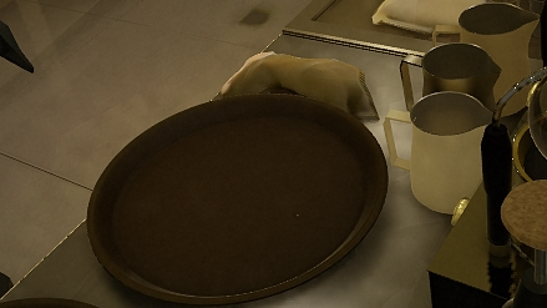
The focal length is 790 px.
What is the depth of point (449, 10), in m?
1.10
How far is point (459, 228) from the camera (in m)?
0.70
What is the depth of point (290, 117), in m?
1.01
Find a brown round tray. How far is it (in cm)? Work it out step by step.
Position in the image: (237, 231)
Edge pixels: (88, 237), (386, 162)
Span in pixels = sqrt((386 - 88)**2 + (237 - 162)**2) = 307 px
Real span ~ 34.2 cm
Depth = focal length * real span / span in pixels = 790 * 34.2 / 307 = 88.0 cm
